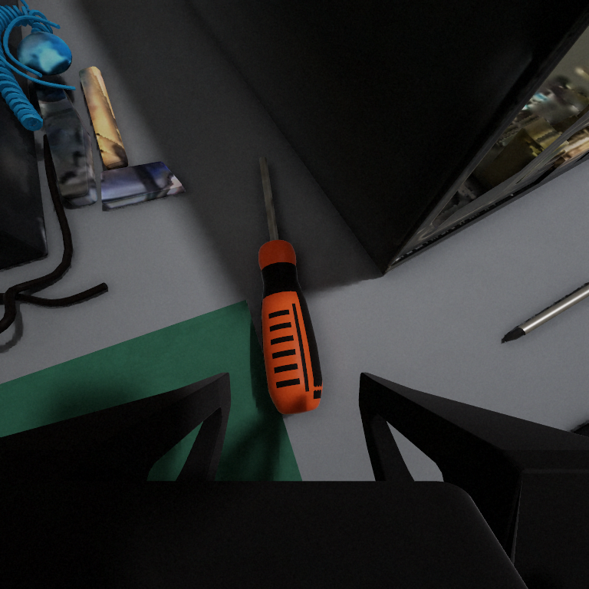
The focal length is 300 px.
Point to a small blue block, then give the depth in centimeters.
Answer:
[153, 175], 21.8 centimeters

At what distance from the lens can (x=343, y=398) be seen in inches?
7.07

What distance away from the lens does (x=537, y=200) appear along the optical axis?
22.3 centimetres

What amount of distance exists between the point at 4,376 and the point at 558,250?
1.230 feet

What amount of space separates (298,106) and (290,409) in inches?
7.25

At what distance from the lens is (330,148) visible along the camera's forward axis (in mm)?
181

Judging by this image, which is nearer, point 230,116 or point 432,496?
point 432,496

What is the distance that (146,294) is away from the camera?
19.9 cm

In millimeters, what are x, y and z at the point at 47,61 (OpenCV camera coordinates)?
(-179, -168, 215)

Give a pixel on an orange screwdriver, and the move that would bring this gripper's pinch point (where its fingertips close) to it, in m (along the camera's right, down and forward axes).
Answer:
(291,352), offset (-0.002, -0.006, 0.039)

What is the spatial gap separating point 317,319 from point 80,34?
1.121 feet

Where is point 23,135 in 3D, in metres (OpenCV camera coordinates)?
(-0.202, -0.119, 0.222)

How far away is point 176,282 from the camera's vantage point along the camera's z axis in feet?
0.66

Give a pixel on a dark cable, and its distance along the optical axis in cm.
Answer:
[9, 301], 17.3 cm

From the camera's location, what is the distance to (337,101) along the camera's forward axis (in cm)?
15.3

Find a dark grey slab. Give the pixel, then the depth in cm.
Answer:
[65, 136], 22.4 cm

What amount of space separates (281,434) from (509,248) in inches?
7.88

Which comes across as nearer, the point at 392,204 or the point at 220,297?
the point at 392,204

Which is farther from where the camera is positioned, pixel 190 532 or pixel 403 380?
pixel 403 380

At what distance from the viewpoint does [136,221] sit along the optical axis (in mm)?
216

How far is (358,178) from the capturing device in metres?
0.17
